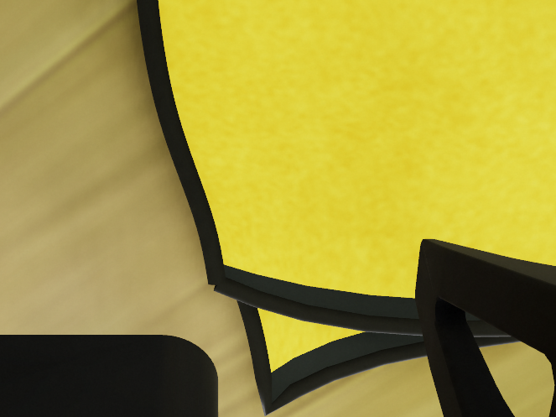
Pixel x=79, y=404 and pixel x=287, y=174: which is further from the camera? pixel x=287, y=174
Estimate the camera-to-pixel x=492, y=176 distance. 21.6 cm
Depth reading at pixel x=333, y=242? 22.2 cm
